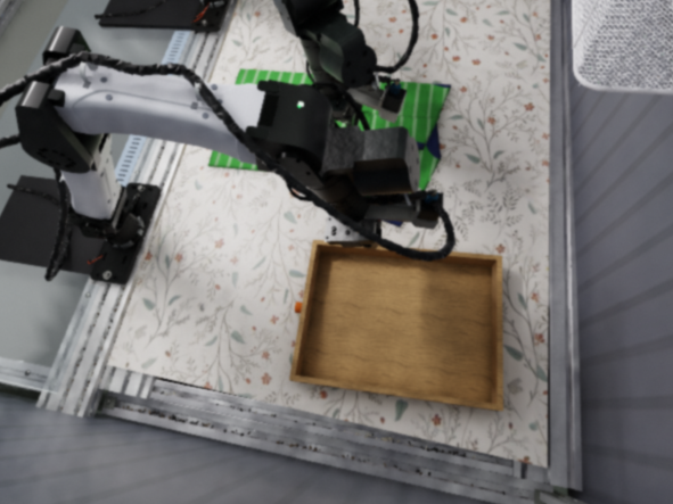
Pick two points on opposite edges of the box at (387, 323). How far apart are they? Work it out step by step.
True size ≈ 30.5 cm
Endpoints: (299, 316), (503, 333)
Size in pixels = sqrt((503 - 299)^2 + (333 - 316)^2) = 205 px
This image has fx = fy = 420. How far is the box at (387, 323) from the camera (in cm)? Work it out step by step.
Distance = focal length * true size / size in pixels = 420 * 30.5 / 205 = 62.5 cm
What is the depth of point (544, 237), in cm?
70.3
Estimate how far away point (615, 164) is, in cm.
59.3
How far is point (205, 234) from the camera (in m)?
0.784
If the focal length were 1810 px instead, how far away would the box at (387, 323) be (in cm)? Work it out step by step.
Distance = focal length * true size / size in pixels = 1810 * 30.5 / 205 = 269.3 cm
